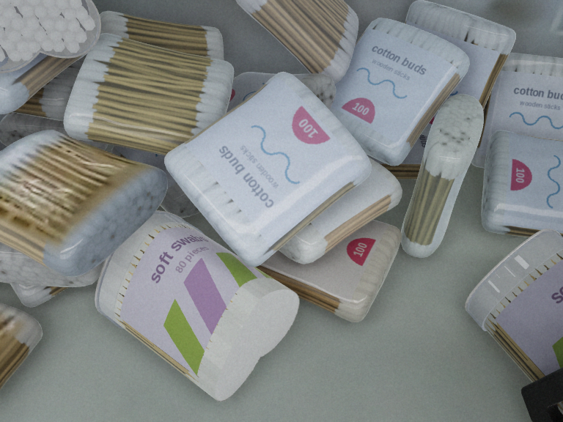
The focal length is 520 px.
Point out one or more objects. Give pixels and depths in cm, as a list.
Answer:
- labelled swab pack (232, 176): 22.5 cm
- swab container (235, 319): 20.8 cm

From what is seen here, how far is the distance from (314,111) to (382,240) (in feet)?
0.263

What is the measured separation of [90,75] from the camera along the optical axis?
0.253 m

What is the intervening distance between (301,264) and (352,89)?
4.11 inches

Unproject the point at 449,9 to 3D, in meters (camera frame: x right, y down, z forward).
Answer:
(0.099, -0.118, 0.303)

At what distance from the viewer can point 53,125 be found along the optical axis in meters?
0.296

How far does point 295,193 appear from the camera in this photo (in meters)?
0.226

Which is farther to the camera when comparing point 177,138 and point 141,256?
point 177,138

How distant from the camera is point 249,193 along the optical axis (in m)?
0.224

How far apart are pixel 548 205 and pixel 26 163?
27.7cm

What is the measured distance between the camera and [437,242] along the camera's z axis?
0.943 ft

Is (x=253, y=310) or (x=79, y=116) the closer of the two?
(x=253, y=310)

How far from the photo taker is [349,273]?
25.5 centimetres

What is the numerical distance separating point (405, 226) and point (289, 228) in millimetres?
92

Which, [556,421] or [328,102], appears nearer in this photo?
[556,421]

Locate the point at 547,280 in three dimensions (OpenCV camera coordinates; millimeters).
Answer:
(118, 31, 230)

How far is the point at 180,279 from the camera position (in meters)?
0.221

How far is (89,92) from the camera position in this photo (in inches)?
9.80
